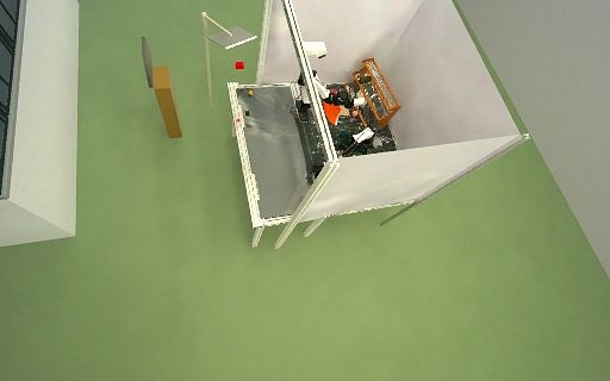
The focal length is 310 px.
camera to pixel [279, 213] longer than camera to the wooden rack @ [378, 107]? Return JSON. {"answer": false}
Pixel [318, 170]: more than 13 ft from the lens or not? Return JSON. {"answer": false}
Depth reading at pixel [244, 170]? Use feet. Return JSON. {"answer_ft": 7.6}
What is the depth value of pixel [234, 113]? Use feet. Return JSON. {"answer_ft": 8.1}
Find the distance between the wooden rack @ [378, 107] and pixel [244, 170]. Use feet. Return JSON. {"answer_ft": 4.0}
How far does the camera sit from pixel [275, 112]? Use feet. Return JSON. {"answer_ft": 8.3}
depth of pixel [277, 185]
Use feet. Return JSON. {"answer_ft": 7.6}
How far away does pixel [248, 133] sit from the point where this was shot? Use feet. Return JSON. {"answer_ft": 7.9}
